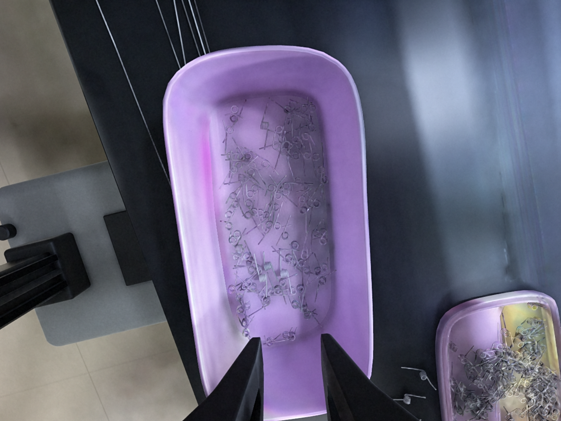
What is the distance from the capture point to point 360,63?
0.165m

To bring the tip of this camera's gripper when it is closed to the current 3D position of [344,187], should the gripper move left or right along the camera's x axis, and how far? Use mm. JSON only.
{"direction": "right", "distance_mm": 25}

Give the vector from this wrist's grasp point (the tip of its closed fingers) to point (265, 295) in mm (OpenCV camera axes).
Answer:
(-12, 0, 70)

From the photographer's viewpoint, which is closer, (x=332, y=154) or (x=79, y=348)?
(x=332, y=154)

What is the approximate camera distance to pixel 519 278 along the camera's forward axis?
7.22 inches

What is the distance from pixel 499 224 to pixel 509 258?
0.066 ft

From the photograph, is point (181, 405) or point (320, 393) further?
point (181, 405)

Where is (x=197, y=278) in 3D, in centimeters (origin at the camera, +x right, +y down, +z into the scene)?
(-3.4, 2.8, 13.5)

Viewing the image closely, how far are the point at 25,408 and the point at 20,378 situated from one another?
0.119 meters

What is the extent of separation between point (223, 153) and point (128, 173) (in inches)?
2.04

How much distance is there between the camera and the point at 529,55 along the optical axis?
0.165 m

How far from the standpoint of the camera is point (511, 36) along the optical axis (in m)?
0.163

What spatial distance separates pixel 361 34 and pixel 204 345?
0.161 meters

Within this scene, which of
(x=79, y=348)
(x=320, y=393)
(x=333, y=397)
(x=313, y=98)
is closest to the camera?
(x=333, y=397)

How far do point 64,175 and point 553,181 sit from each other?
3.228 ft

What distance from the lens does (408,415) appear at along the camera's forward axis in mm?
60

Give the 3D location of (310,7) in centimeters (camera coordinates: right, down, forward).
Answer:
(1.5, -9.8, 16.0)

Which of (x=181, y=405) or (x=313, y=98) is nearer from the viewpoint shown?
(x=313, y=98)

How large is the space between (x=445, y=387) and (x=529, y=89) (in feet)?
0.546

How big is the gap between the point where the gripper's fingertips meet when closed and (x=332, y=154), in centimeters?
9.1

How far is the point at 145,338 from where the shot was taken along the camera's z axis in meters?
1.124

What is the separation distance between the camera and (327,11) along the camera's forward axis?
0.527 ft

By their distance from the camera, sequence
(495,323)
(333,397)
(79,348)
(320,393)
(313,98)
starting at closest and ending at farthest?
(333,397) < (320,393) < (313,98) < (495,323) < (79,348)

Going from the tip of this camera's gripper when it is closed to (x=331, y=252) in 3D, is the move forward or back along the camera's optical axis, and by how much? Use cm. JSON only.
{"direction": "forward", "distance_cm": 6.8}

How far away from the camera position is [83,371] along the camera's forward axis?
114.1cm

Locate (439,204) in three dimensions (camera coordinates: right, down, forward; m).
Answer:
(0.085, -0.003, 0.176)

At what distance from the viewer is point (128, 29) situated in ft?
0.529
